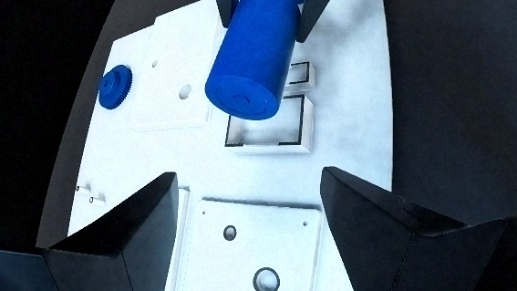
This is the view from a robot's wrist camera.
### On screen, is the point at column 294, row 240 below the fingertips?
Yes

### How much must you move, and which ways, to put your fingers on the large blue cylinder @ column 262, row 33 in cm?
Right by 1cm / up by 5cm / forward by 4cm

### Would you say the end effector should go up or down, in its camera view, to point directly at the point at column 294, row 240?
Down

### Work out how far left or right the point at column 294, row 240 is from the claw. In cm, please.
Right by 4cm

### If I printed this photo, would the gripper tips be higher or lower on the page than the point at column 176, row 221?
Higher

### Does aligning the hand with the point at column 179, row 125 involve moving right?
No

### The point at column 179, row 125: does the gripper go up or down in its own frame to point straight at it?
Down

